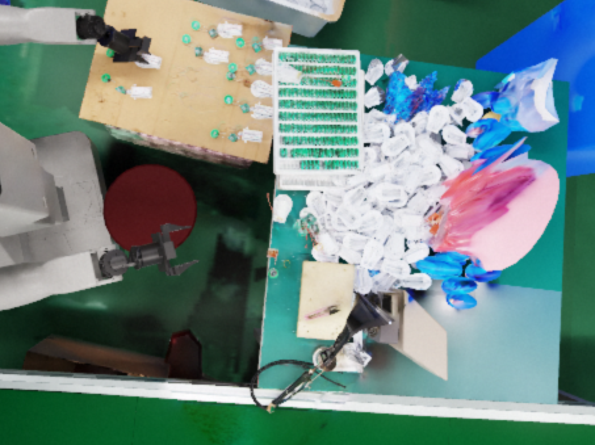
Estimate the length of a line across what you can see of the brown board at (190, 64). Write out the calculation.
Actual size: about 45.1 cm
Opposite edges: (172, 140), (206, 4)
Size in pixels = sqrt((206 - 172)^2 + (140 - 4)^2) = 140 px
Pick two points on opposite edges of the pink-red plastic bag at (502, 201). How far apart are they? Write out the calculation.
Actual size: about 38.1 cm
Opposite edges: (446, 250), (547, 164)
Size in pixels = sqrt((547 - 446)^2 + (250 - 164)^2) = 133 px
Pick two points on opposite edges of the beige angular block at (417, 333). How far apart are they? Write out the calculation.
Actual size: about 12.7 cm
Opposite edges: (400, 351), (433, 317)
Size in pixels = sqrt((433 - 400)^2 + (351 - 317)^2) = 47 px
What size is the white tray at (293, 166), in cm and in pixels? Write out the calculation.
Actual size: about 36.4 cm
Opposite edges: (317, 48), (317, 174)
Size in pixels = 174 - 48 = 126 px
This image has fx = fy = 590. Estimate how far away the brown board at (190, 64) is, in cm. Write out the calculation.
Depth = focal length * actual size / size in pixels = 590 * 45.1 / 140 = 190.1 cm
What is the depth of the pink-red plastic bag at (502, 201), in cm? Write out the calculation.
Depth = focal length * actual size / size in pixels = 590 * 38.1 / 133 = 169.0 cm
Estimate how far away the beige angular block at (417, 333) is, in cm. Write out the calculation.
Depth = focal length * actual size / size in pixels = 590 * 12.7 / 47 = 159.4 cm
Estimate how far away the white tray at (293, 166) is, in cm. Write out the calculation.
Depth = focal length * actual size / size in pixels = 590 * 36.4 / 126 = 170.4 cm
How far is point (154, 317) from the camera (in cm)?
233.2
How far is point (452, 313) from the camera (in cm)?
174.6
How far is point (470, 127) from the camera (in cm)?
173.2
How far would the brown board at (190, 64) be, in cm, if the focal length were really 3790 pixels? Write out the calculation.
Depth = focal length * actual size / size in pixels = 3790 * 45.1 / 140 = 1220.9 cm
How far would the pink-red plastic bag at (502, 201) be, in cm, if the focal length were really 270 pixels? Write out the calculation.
Depth = focal length * actual size / size in pixels = 270 * 38.1 / 133 = 77.3 cm
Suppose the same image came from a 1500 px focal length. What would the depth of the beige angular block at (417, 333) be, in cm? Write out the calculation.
Depth = focal length * actual size / size in pixels = 1500 * 12.7 / 47 = 405.3 cm
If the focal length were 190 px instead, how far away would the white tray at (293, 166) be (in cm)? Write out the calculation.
Depth = focal length * actual size / size in pixels = 190 * 36.4 / 126 = 54.9 cm
